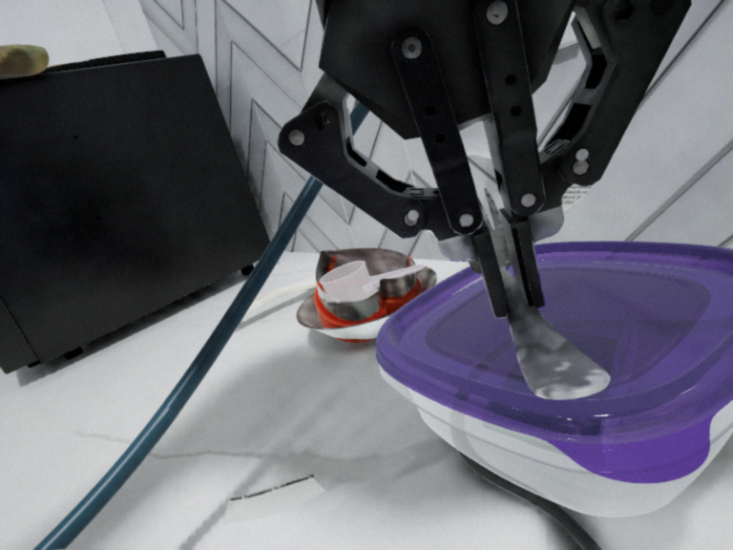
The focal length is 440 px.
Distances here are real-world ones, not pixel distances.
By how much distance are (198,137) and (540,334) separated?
60.6 centimetres

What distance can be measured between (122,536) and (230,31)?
0.651 meters

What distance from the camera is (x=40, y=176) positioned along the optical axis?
513 mm

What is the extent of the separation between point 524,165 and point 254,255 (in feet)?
1.960

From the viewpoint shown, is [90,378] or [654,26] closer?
[654,26]

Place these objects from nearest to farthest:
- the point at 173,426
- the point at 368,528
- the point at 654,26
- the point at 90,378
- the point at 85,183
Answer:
the point at 654,26 < the point at 368,528 < the point at 173,426 < the point at 90,378 < the point at 85,183

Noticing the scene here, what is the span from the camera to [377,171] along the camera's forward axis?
165mm

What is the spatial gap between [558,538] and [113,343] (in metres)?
0.587

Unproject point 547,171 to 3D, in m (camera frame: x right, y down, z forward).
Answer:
(0.061, -0.035, 0.149)

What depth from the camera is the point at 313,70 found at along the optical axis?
1.802ft

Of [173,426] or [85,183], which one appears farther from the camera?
[85,183]

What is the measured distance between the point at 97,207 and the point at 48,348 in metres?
0.180

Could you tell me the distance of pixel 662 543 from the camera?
0.160 meters

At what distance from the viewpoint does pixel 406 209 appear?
0.504 ft

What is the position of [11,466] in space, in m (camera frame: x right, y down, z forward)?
(-0.285, 0.154, 0.353)

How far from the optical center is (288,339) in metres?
0.432

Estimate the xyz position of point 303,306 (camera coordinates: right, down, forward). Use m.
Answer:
(-0.060, 0.030, 0.419)

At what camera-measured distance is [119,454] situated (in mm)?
323

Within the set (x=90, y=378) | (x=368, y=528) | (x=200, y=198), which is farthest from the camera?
(x=200, y=198)

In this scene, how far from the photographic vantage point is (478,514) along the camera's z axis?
0.193m

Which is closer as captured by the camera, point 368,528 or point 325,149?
point 325,149

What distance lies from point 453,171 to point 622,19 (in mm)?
63

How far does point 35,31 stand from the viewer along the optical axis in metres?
0.734
